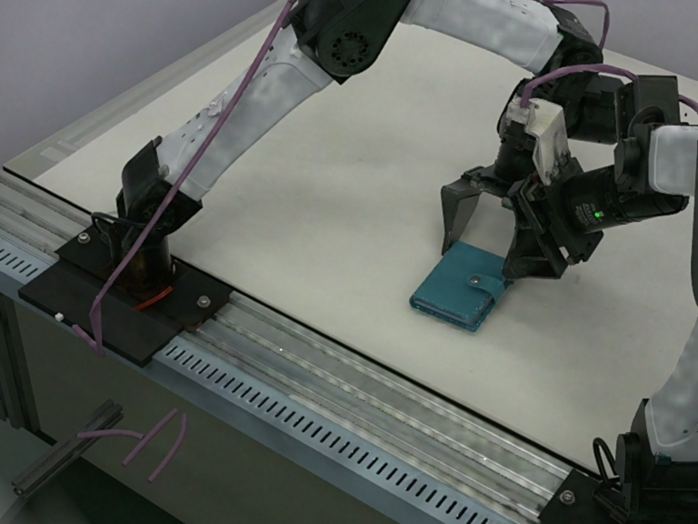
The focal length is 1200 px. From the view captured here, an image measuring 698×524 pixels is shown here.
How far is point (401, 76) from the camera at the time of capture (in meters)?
1.649

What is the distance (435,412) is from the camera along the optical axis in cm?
119.4

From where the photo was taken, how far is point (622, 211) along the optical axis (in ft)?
3.617

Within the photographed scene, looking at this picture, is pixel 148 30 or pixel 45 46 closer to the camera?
pixel 45 46

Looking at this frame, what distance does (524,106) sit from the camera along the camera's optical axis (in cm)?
109.4

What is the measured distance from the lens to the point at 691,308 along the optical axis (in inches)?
51.60

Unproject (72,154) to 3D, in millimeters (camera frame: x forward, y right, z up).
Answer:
(1496, -344, 134)

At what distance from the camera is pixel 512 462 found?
1147 mm

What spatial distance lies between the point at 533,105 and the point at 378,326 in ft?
1.007

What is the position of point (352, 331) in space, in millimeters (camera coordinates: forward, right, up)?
(1271, 3, -73)

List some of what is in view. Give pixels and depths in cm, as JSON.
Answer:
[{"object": "teal card holder", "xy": [453, 284], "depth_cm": 129.6}]

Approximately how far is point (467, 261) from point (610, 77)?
25.5cm

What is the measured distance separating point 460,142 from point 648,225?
0.265 metres

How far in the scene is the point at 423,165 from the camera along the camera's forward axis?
58.94 inches

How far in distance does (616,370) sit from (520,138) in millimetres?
279

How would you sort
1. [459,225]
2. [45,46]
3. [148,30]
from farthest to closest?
1. [148,30]
2. [45,46]
3. [459,225]

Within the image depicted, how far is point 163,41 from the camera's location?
1.698 metres

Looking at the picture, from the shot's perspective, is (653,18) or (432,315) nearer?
(432,315)
